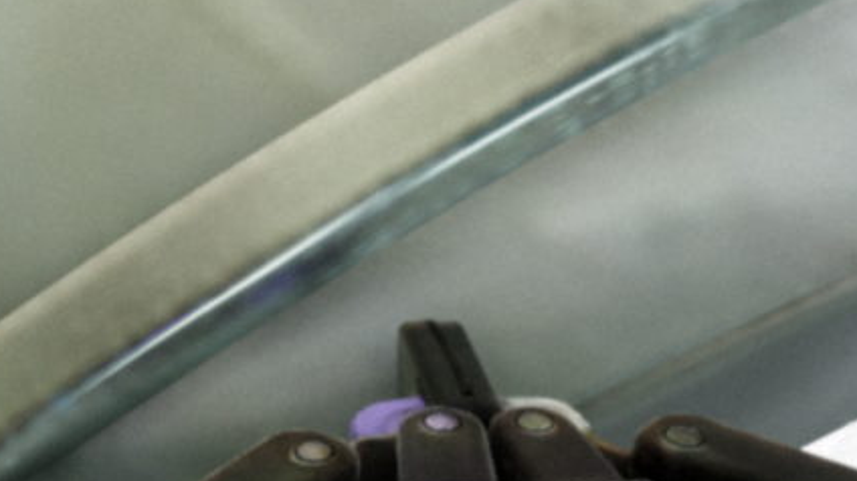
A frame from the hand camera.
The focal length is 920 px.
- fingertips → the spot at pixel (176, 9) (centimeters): 15.9
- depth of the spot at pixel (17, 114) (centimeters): 25.3
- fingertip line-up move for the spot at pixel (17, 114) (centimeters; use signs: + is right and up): -9.7, 2.9
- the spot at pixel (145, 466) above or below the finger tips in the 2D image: below
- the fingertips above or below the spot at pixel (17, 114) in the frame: below
